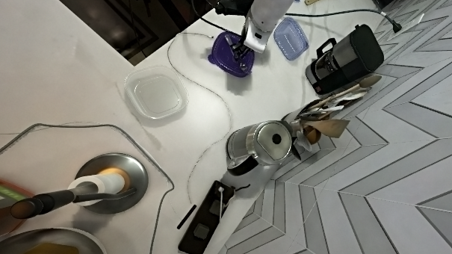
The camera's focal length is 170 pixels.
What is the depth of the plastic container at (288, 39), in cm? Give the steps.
Real span: about 16.1 cm
Edges: (279, 23), (300, 55)
Span in the image = sqrt((300 - 279)^2 + (55 - 23)^2) = 38 px
Distance = focal length * real span / span in the image = 170 * 16.1 / 38 = 72.0 cm
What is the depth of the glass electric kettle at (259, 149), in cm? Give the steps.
Real span: about 12.4 cm
Edges: (252, 124), (264, 165)
Span in the image = sqrt((264 - 252)^2 + (165 - 124)^2) = 43 px
Distance = focal length * real span / span in the image = 170 * 12.4 / 43 = 49.0 cm
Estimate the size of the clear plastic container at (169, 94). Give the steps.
Real span: about 16.9 cm
Edges: (144, 67), (168, 116)
Span in the image = sqrt((168 - 144)^2 + (116 - 67)^2) = 55 px
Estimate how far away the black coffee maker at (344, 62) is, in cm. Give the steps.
Real span: about 15.6 cm
Edges: (333, 48), (358, 78)
Span in the image = sqrt((358 - 333)^2 + (78 - 48)^2) = 39 px
Distance = focal length * real span / span in the image = 170 * 15.6 / 39 = 68.0 cm
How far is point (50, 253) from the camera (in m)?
0.42
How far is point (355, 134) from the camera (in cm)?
51.4
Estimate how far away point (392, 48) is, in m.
0.73
